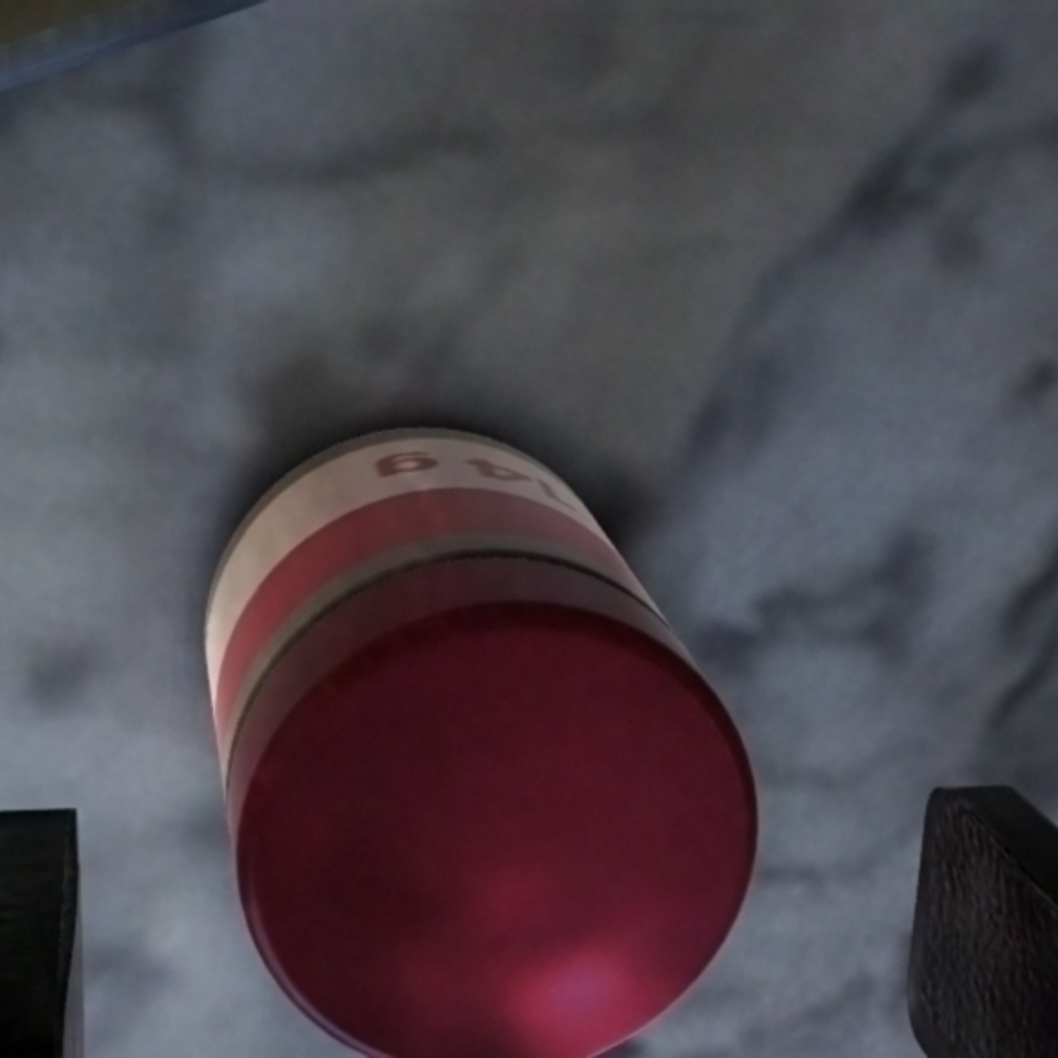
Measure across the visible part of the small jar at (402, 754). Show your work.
Actual size ≈ 4.2 cm
Edges: (222, 778), (728, 712)
Apparent size = √((728 − 222)² + (778 − 712)²) = 510 px
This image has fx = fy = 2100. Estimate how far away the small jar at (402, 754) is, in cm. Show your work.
Depth = focal length × actual size / apparent size = 2100 × 4.2 / 510 = 17.3 cm
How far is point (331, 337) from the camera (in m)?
0.21
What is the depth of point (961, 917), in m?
0.16
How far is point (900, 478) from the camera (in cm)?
22.4
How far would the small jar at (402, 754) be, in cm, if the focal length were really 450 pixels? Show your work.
Depth = focal length × actual size / apparent size = 450 × 4.2 / 510 = 3.7 cm
